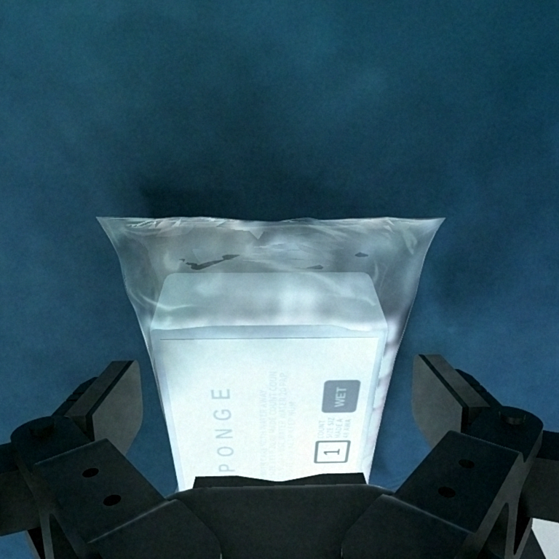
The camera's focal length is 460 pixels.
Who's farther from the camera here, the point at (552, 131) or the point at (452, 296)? the point at (452, 296)
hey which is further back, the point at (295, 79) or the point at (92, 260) the point at (92, 260)
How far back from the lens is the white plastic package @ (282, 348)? 13.4 centimetres
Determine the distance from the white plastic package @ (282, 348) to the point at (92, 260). 7.0 centimetres
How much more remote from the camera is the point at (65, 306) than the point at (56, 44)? 4.6 centimetres
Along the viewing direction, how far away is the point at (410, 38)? 11.8 centimetres
